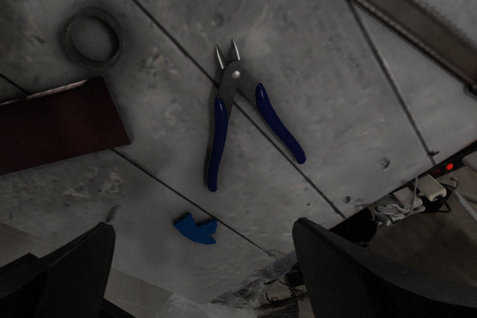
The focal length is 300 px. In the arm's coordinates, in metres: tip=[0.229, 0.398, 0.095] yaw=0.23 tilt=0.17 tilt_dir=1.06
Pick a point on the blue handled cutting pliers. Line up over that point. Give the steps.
Blue handled cutting pliers: pixel (228, 80)
Going straight down, the gripper lands at: (182, 109)
Offset right in the picture: about 0.032 m
Offset up in the picture: about 0.023 m
Picture right, in the arm's axes = (cos(yaw), sin(yaw)) = (cos(0.23), sin(0.23)) = (0.974, 0.228)
Picture up, in the arm's axes = (-sin(yaw), cos(yaw)) = (-0.228, 0.974)
Move = offset right * picture right + offset up * picture up = 0.032 * (0.974, 0.228) + 0.023 * (-0.228, 0.974) = (0.026, 0.030) m
Goal = tip + move = (0.229, 0.398) + (0.026, 0.030) = (0.255, 0.428) m
Distance to move = sqrt(0.026^2 + 0.030^2) = 0.040 m
Already lined up (within 0.02 m)? 0.040 >= 0.02, so no
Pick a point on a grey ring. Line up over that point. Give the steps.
Grey ring: pixel (115, 24)
Going straight down, the gripper lands at: (182, 109)
Offset right in the picture: about -0.033 m
Offset up in the picture: about 0.063 m
Picture right, in the arm's axes = (cos(yaw), sin(yaw)) = (cos(0.23), sin(0.23)) = (0.974, 0.228)
Picture up, in the arm's axes = (-sin(yaw), cos(yaw)) = (-0.228, 0.974)
Move = offset right * picture right + offset up * picture up = -0.033 * (0.974, 0.228) + 0.063 * (-0.228, 0.974) = (-0.047, 0.054) m
Goal = tip + move = (0.229, 0.398) + (-0.047, 0.054) = (0.182, 0.452) m
Distance to move = sqrt((-0.047)^2 + 0.054^2) = 0.072 m
Already lined up (within 0.02 m)? 0.072 >= 0.02, so no
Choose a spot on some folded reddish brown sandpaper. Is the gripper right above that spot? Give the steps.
Folded reddish brown sandpaper: pixel (77, 115)
Going straight down, the gripper lands at: (182, 109)
Offset right in the picture: about -0.071 m
Offset up in the picture: about 0.006 m
Picture right, in the arm's axes = (cos(yaw), sin(yaw)) = (cos(0.23), sin(0.23)) = (0.974, 0.228)
Picture up, in the arm's axes = (-sin(yaw), cos(yaw)) = (-0.228, 0.974)
Move = offset right * picture right + offset up * picture up = -0.071 * (0.974, 0.228) + 0.006 * (-0.228, 0.974) = (-0.071, -0.010) m
Goal = tip + move = (0.229, 0.398) + (-0.071, -0.010) = (0.158, 0.388) m
Distance to move = sqrt((-0.071)^2 + (-0.010)^2) = 0.072 m
Lined up (within 0.02 m)? 0.072 >= 0.02, so no
